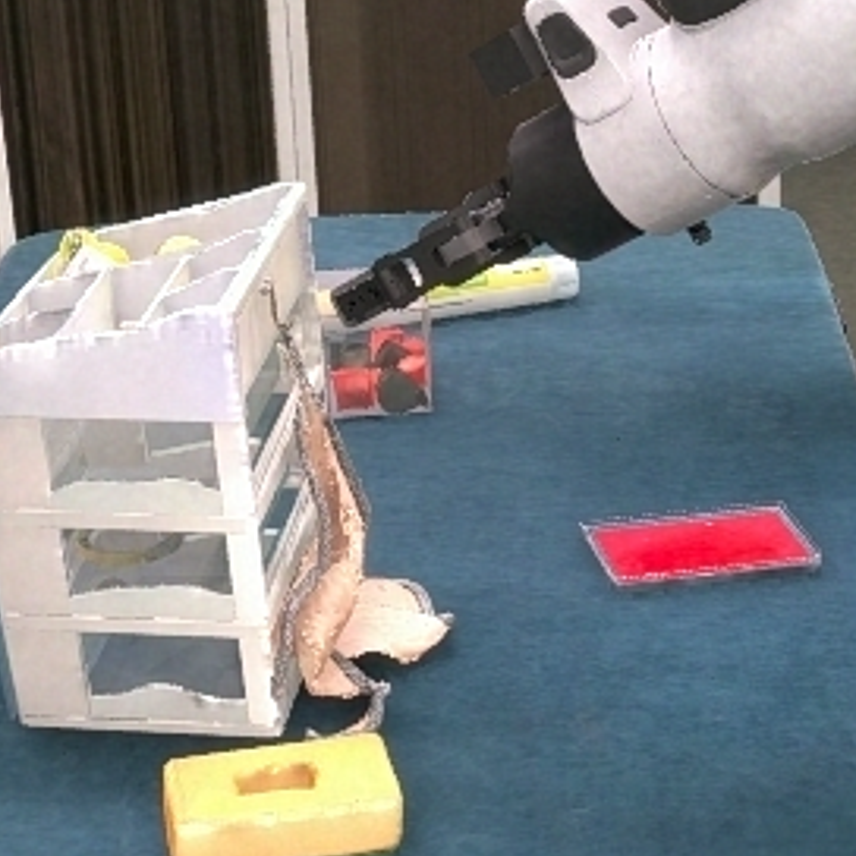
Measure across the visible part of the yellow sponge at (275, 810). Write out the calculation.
True size ≈ 11.2 cm
Edge pixels: (167, 825), (399, 794)
Size in the image = √((399 − 167)² + (825 − 794)²) = 234 px
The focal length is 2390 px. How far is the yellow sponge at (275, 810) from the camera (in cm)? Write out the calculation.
Distance from the camera = focal length × true size ÷ size in the image = 2390 × 11.2 ÷ 234 = 114.4 cm
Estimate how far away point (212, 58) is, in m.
2.448
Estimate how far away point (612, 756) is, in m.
1.227
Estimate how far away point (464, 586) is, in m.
1.427
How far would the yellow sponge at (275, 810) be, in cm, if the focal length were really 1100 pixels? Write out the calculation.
Distance from the camera = focal length × true size ÷ size in the image = 1100 × 11.2 ÷ 234 = 52.6 cm
